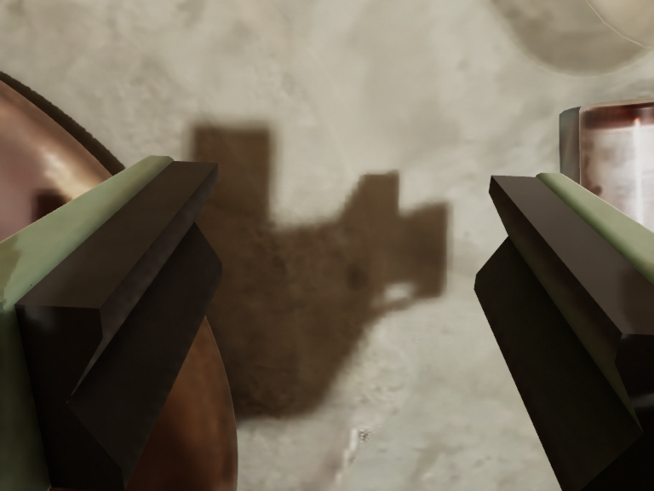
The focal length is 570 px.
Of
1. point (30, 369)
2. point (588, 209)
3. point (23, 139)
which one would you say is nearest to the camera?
point (30, 369)

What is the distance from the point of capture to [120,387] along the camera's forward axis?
0.062m

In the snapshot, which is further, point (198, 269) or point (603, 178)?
point (603, 178)

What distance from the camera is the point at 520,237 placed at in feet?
0.259

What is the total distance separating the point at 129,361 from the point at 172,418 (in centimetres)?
11.1

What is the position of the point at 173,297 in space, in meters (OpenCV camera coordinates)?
(-0.022, 0.007, 0.081)

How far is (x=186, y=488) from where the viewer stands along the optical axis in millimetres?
174

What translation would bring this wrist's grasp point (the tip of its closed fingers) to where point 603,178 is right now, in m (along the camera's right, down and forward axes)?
(0.081, -0.017, 0.075)

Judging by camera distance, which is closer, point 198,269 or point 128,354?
point 128,354

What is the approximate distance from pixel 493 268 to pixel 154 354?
0.187 feet

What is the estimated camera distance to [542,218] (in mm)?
76

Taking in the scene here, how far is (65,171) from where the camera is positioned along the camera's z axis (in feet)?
0.494

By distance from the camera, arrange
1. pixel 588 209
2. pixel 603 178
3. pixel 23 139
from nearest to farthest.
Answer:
pixel 588 209, pixel 23 139, pixel 603 178

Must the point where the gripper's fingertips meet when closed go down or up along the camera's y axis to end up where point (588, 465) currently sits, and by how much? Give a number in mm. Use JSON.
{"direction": "down", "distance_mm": 26}

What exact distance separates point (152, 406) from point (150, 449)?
0.117m

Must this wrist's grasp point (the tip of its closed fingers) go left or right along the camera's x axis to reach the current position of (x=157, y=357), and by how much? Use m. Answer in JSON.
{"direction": "left", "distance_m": 0.025}

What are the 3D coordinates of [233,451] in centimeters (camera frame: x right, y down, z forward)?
(-2.9, 6.4, 17.8)

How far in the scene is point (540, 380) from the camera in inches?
2.78

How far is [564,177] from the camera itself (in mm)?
91

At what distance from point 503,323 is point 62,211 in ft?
0.205

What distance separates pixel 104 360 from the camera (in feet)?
0.203

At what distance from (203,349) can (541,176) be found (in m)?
0.110

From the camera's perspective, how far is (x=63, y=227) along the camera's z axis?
6.4 centimetres

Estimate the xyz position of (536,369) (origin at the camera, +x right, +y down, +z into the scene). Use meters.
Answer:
(0.027, 0.016, 0.072)

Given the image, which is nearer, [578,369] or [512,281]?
[578,369]

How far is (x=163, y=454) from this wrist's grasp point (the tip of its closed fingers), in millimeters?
110

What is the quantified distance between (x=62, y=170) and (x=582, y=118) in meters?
0.154
